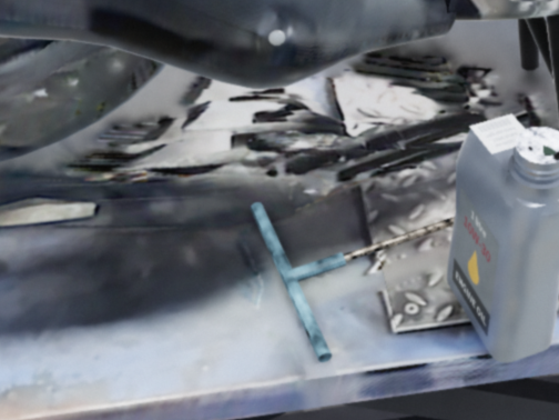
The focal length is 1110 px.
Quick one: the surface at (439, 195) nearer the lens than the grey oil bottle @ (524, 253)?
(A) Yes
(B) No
(B)
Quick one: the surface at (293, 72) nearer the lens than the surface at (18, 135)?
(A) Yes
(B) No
(A)
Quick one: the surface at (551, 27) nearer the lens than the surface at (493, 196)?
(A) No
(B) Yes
(A)
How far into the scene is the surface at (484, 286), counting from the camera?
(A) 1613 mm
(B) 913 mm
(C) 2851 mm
(B)
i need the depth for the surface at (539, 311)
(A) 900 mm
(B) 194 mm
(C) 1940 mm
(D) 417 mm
(A)
